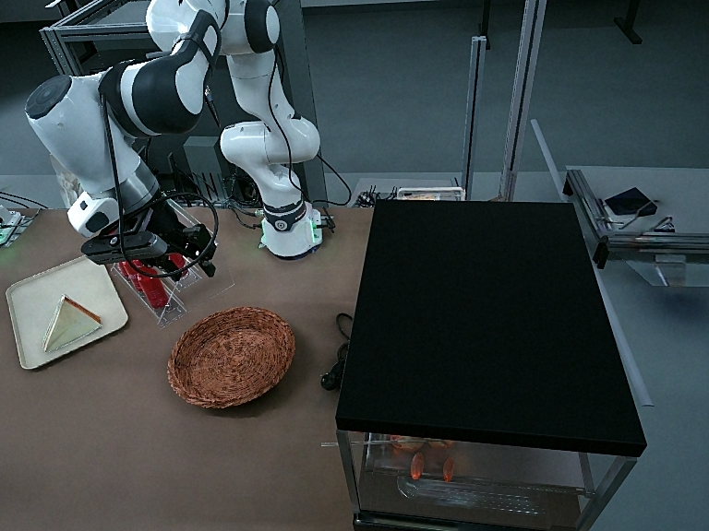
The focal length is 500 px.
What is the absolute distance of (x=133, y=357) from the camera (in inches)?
49.29

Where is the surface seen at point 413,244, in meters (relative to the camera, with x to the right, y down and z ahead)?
(0.098, -0.035, 0.836)

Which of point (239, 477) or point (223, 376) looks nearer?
point (239, 477)

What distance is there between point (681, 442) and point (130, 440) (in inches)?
69.92

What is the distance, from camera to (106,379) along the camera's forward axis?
1.21 metres

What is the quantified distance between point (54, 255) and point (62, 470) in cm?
78.9

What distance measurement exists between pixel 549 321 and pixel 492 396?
0.507 ft

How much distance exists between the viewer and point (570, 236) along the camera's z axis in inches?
32.31

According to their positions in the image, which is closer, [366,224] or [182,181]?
[366,224]

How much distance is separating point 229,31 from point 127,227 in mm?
474

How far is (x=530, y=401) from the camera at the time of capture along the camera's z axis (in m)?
0.60

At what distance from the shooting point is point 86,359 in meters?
1.26

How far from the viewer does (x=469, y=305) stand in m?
0.73

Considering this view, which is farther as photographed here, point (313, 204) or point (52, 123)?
point (313, 204)

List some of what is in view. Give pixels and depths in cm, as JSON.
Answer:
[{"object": "brown basket", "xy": [217, 376], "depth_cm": 116.6}, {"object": "sandwich", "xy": [79, 317], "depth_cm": 128.5}, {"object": "black food warmer", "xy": [489, 289], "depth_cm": 74.6}, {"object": "white tray", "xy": [41, 295], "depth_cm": 144.2}]

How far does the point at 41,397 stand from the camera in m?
1.18

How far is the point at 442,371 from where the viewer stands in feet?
2.12

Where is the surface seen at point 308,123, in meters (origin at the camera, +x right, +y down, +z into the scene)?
(-0.115, -0.357, 1.249)
